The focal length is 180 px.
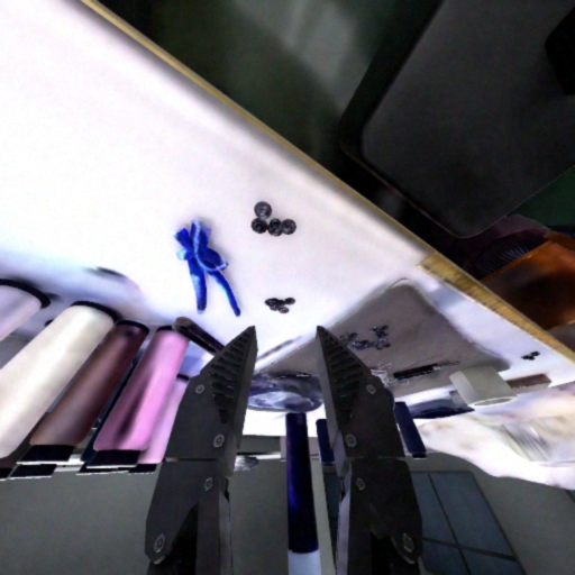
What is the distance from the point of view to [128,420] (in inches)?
5.12

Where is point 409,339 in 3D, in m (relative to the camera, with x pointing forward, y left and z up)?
(0.223, -0.153, -0.065)

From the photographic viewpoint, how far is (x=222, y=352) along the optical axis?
0.114 meters

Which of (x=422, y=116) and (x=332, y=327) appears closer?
(x=332, y=327)

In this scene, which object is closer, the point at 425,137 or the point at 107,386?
the point at 107,386

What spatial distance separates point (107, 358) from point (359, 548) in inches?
7.93

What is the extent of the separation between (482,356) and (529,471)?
29.10 inches

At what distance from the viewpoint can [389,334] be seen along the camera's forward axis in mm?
209

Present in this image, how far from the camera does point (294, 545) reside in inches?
13.49

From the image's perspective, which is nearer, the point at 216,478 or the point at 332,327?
the point at 216,478

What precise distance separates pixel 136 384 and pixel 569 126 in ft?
3.139

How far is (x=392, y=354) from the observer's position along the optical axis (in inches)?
9.87

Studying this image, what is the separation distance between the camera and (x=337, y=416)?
8.3 cm

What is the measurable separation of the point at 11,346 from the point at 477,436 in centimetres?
111.6

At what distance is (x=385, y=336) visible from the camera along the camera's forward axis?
21.1 centimetres

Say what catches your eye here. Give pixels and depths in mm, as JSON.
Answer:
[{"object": "cream thread spool", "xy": [57, 356], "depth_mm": 127}, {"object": "grey brown work mat", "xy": [417, 337], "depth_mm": 219}, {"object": "brown thread spool", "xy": [46, 444], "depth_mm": 114}, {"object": "white tape roll", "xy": [477, 390], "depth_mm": 279}, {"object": "pink thread spool", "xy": [160, 365], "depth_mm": 160}, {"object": "shiny blue accessory", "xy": [189, 240], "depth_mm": 112}]

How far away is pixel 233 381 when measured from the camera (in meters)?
0.099

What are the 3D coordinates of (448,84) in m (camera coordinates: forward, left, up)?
(0.366, -0.332, 0.418)
